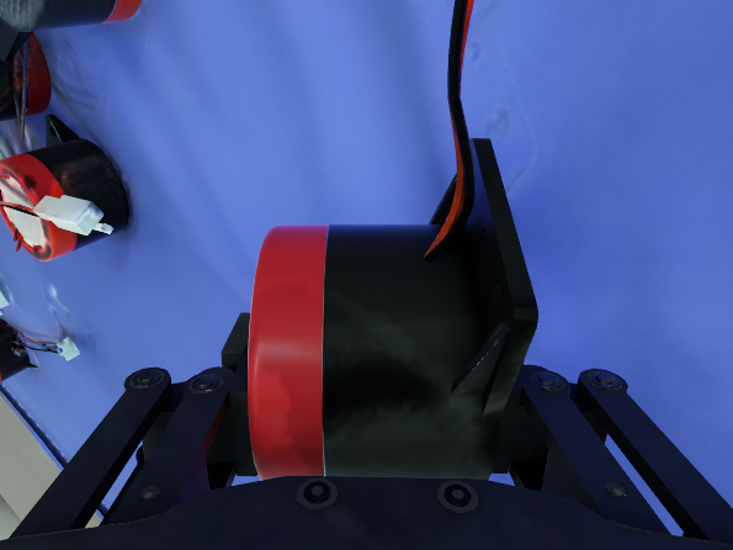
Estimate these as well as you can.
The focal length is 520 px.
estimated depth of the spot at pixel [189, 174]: 9 inches
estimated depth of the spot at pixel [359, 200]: 7 inches
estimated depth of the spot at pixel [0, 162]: 9 inches
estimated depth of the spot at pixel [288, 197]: 8 inches
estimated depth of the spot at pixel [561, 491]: 3 inches
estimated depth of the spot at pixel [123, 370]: 14 inches
